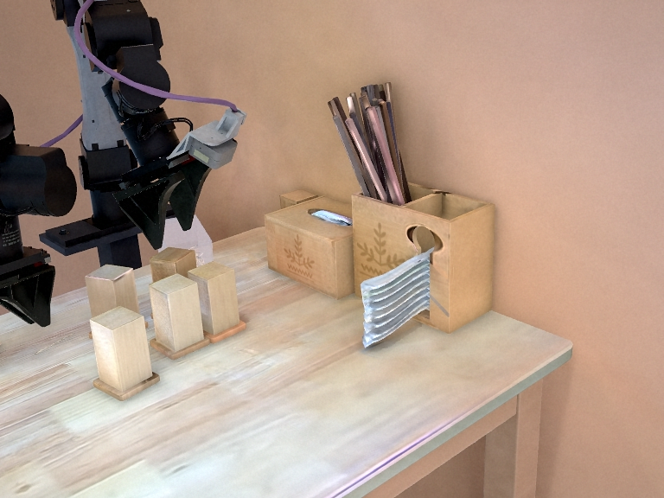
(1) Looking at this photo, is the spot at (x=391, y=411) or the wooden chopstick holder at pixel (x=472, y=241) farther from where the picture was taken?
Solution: wooden chopstick holder at pixel (x=472, y=241)
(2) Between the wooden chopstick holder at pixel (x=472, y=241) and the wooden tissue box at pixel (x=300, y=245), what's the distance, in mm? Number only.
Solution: 259
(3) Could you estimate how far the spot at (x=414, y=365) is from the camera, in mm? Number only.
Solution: 939
